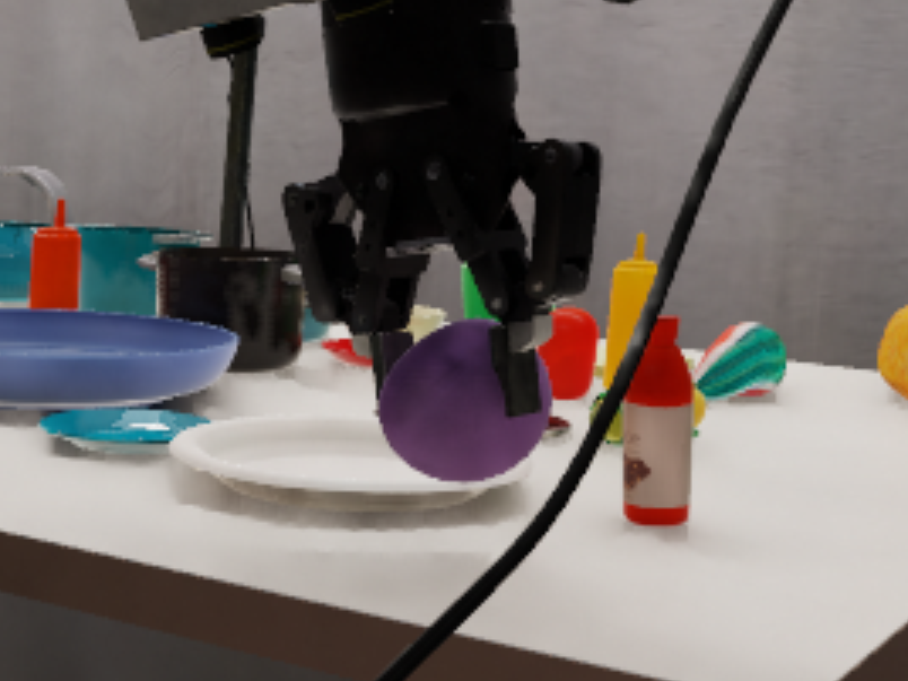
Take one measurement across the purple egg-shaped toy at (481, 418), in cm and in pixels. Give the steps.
Real size ≈ 6.4 cm
Endpoints: (410, 347), (523, 460)
Size in pixels = sqrt((523 - 410)^2 + (460 - 347)^2) = 160 px
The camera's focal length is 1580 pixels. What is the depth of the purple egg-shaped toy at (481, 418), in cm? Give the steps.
Depth = focal length * real size / size in pixels = 1580 * 6.4 / 160 = 63.2 cm
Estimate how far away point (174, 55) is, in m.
2.013
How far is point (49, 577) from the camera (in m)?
0.641
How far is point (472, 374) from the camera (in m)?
0.605
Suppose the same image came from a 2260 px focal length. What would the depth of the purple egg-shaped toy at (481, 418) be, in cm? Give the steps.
Depth = focal length * real size / size in pixels = 2260 * 6.4 / 160 = 90.4 cm
